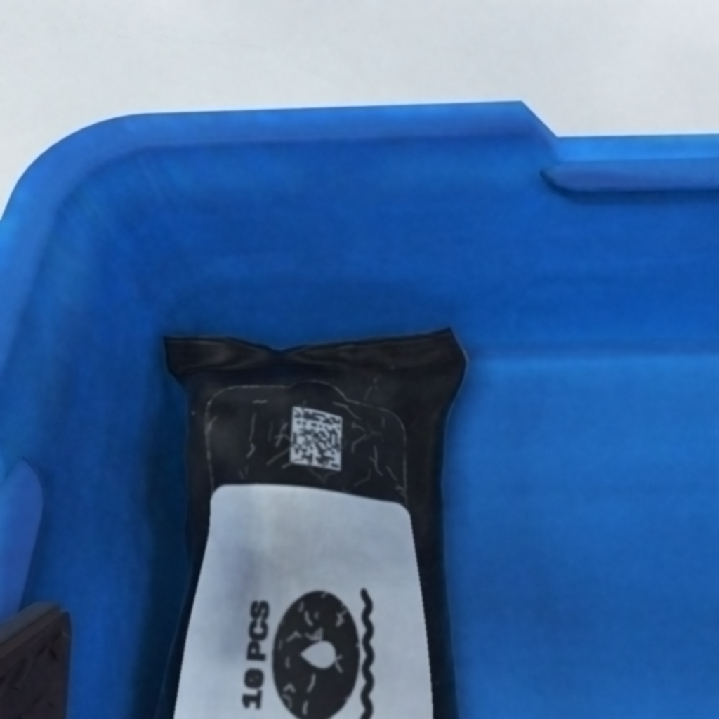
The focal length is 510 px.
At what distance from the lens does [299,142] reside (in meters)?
0.117

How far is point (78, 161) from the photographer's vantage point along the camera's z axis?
0.370 feet

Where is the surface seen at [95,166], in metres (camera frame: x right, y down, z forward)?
(-0.058, -0.043, 0.113)

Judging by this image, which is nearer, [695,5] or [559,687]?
[559,687]

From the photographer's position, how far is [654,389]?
0.566 ft

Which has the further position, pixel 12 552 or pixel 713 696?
pixel 713 696

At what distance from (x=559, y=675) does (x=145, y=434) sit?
0.409 ft

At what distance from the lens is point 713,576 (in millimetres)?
147

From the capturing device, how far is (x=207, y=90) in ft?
0.798

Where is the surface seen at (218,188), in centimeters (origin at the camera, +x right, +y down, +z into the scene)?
(-3.4, -4.2, 12.5)

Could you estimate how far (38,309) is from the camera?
0.329ft

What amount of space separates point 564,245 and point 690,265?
39mm

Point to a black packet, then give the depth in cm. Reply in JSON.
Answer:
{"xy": [369, 635], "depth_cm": 10.8}

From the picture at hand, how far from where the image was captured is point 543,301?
0.160 metres

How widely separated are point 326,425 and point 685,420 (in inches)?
4.82

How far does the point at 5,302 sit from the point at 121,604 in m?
0.069

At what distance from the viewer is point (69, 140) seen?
116mm

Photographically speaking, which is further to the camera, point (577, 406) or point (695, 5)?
point (695, 5)
